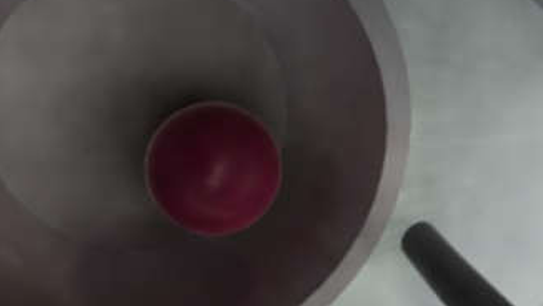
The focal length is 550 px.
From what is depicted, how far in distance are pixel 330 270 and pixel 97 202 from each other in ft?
0.316

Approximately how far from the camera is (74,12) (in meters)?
0.207

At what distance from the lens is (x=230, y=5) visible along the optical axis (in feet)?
0.726

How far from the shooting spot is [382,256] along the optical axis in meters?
0.219

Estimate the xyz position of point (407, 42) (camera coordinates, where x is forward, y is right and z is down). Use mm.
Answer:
(193, 48, -39)

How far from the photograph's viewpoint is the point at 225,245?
0.787 ft

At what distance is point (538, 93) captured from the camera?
0.218 metres

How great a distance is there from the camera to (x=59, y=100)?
0.703 ft

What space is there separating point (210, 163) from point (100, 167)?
59 millimetres

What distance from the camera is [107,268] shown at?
22.6 cm

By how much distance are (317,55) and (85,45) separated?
0.083 meters

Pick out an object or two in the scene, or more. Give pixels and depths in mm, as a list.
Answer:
- magenta ball (229,153): 190 mm

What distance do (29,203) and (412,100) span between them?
149 mm

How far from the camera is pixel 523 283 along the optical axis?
251 mm

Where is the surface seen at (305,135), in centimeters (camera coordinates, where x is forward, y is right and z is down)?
(23.4, 1.5, -0.7)
